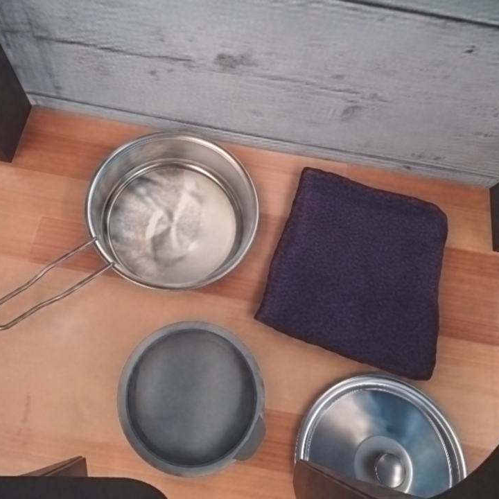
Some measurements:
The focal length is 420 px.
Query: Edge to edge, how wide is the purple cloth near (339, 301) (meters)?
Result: Close to 0.100 m.
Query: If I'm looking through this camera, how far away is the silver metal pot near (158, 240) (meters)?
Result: The camera is 0.262 m from the silver metal pot near (158, 240).
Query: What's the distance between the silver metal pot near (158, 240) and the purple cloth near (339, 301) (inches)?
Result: That's roughly 4.5 in.
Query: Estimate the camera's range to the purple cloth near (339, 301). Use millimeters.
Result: 248 mm or so.
